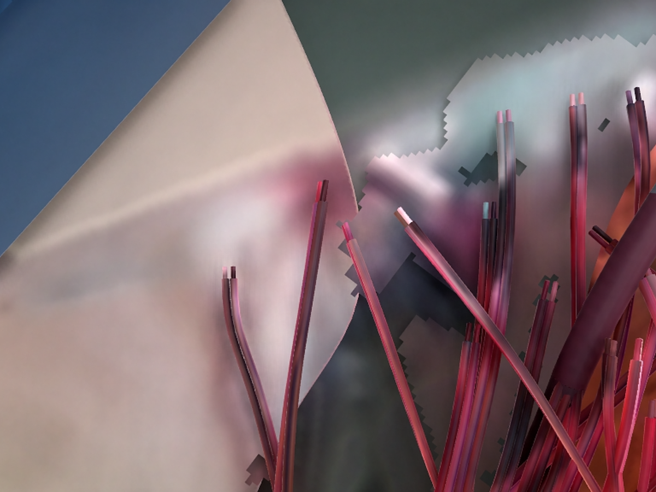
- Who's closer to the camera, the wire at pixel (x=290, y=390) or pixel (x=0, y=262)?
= wire at pixel (x=290, y=390)
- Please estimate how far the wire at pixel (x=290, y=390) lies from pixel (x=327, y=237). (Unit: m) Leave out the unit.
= 0.043
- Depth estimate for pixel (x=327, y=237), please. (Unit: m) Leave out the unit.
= 0.143
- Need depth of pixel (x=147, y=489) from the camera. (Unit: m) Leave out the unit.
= 0.135
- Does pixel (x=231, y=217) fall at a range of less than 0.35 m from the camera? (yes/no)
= yes
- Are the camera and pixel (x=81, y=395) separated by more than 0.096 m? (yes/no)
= yes
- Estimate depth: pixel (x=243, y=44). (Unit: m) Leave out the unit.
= 0.145
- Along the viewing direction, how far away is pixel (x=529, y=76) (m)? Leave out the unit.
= 0.150
